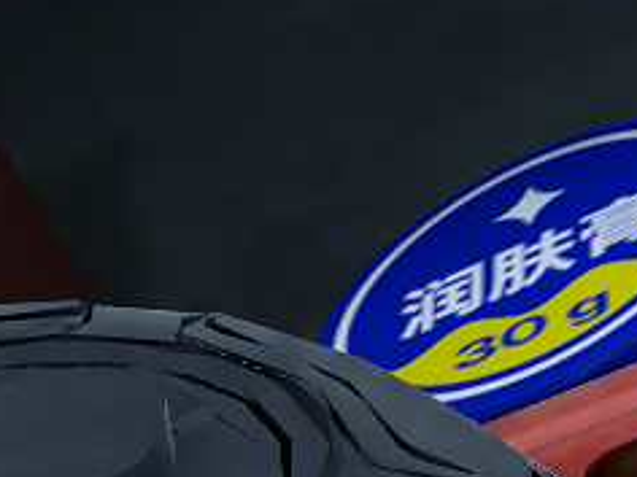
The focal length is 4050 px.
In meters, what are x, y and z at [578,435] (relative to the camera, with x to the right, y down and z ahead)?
(0.032, 0.025, 0.505)

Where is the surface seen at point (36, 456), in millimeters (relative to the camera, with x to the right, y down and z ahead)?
(-19, 15, 273)

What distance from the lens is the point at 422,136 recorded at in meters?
0.667

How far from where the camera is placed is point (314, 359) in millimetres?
294

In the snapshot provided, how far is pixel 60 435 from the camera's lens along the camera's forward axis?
275mm

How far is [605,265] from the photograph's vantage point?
532mm

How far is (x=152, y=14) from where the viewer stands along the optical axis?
77.5 cm

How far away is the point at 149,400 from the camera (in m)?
0.277

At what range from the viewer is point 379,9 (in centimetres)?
72.1

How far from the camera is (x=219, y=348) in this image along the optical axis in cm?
29.3

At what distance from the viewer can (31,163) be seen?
743 mm

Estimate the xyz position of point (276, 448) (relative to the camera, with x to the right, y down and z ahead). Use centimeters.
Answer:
(-0.3, 1.4, 27.8)
